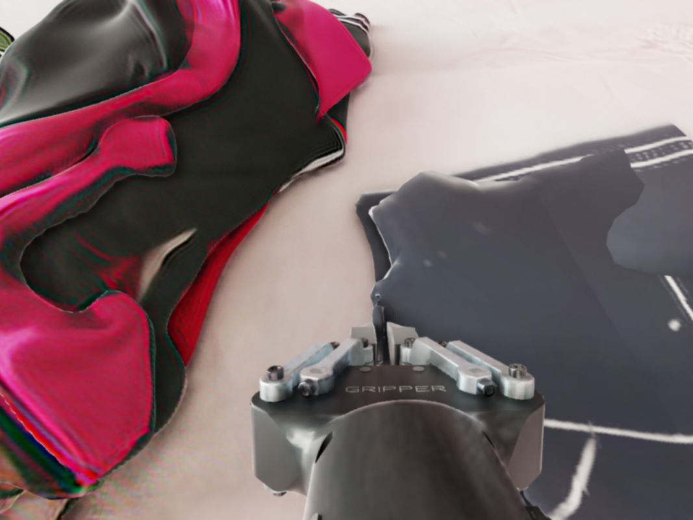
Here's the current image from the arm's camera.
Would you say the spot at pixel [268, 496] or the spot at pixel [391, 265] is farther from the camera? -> The spot at pixel [391, 265].
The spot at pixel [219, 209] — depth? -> ~30.1 cm.
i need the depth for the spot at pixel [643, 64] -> ~42.2 cm.
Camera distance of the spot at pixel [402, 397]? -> ~11.6 cm.
